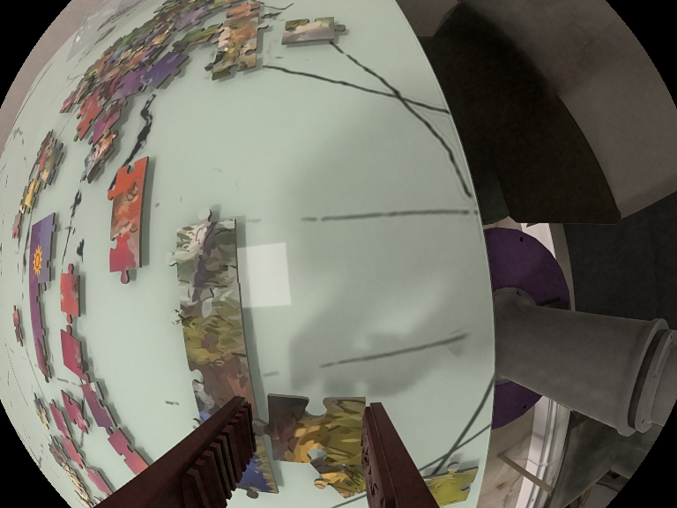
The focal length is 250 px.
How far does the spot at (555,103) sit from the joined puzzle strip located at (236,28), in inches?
It comes to 15.6 inches.
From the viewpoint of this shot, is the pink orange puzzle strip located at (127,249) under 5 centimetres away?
no
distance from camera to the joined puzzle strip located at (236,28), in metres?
The camera is 0.117 metres from the joined puzzle strip located at (236,28).
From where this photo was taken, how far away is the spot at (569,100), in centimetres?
Depth: 20.1 centimetres.
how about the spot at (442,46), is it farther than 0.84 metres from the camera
no
